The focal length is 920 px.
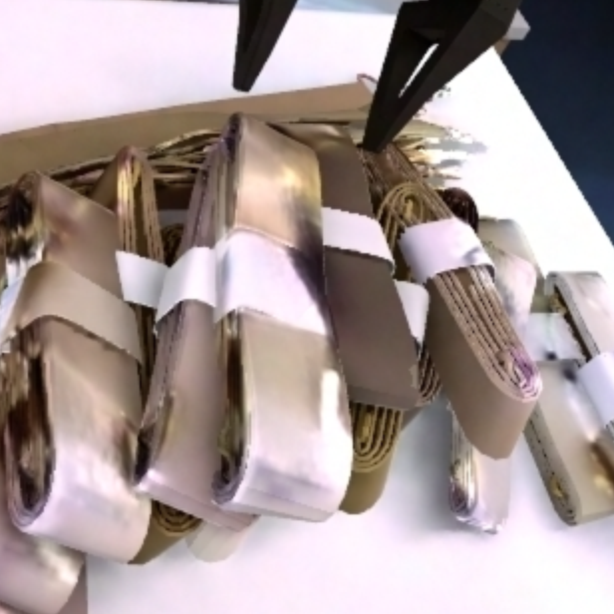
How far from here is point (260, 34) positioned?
360 mm

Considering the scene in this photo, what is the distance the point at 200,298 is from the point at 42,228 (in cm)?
7.6

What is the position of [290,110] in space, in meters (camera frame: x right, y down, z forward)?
(-0.012, -0.136, 0.630)

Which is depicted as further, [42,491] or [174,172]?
[174,172]

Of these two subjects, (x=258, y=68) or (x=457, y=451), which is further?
(x=457, y=451)

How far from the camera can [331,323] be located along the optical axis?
1.234ft

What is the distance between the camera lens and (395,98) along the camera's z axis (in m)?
0.41

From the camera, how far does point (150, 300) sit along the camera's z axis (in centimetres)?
40.0

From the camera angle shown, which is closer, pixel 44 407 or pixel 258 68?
pixel 44 407

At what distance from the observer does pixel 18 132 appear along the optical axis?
0.53 m

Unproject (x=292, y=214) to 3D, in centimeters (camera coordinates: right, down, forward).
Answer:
(-0.7, -4.1, 40.0)

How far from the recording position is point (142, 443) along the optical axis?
326mm

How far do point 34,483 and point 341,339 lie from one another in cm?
13.3

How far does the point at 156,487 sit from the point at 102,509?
21 mm

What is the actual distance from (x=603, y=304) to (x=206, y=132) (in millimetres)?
270

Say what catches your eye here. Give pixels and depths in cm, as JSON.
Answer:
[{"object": "wrapped strap", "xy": [278, 307], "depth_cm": 36.2}, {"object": "beige strap", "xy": [355, 94], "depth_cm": 66.6}]

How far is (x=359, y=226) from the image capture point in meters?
0.44

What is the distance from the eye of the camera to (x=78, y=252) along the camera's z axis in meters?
0.39
